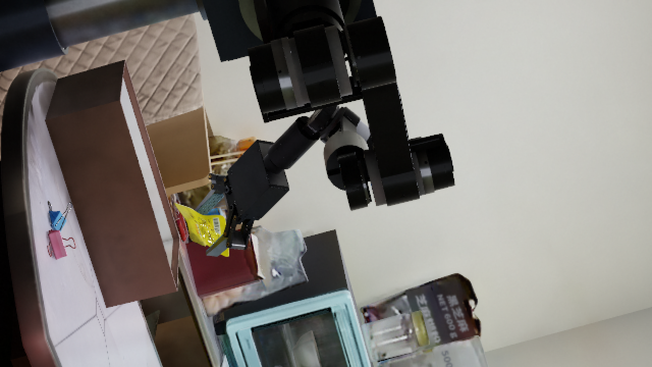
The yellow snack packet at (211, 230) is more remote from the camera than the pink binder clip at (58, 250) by 0.40 m.
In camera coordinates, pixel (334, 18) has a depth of 2.27 m.
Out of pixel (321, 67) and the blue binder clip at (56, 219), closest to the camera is pixel (321, 67).
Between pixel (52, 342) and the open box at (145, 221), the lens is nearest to pixel (52, 342).
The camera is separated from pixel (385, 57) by 2.17 m.
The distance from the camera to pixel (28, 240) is 2.45 m.
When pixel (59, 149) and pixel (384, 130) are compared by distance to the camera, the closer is pixel (384, 130).
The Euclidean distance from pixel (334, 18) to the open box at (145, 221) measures 0.73 m.
